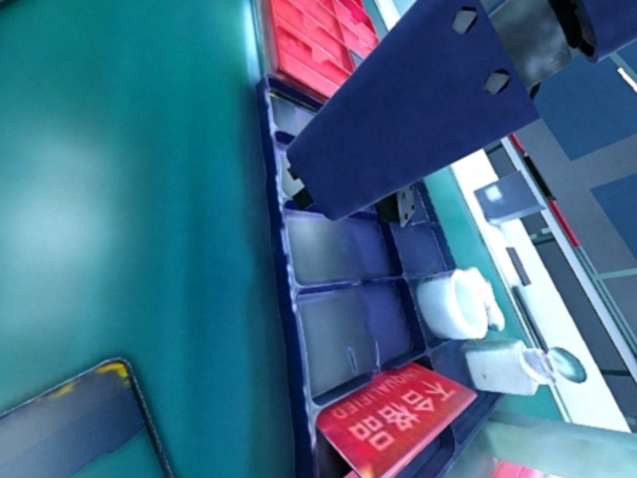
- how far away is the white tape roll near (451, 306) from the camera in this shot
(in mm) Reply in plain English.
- The white tape roll near (451, 306) lies at roughly 303mm from the camera.
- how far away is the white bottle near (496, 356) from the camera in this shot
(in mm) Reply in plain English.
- The white bottle near (496, 356) lies at roughly 322mm from the camera.
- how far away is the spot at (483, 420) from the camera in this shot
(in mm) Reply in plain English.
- The spot at (483, 420) lies at roughly 312mm from the camera.
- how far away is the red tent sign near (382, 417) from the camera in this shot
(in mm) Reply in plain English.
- The red tent sign near (382, 417) lies at roughly 194mm from the camera.
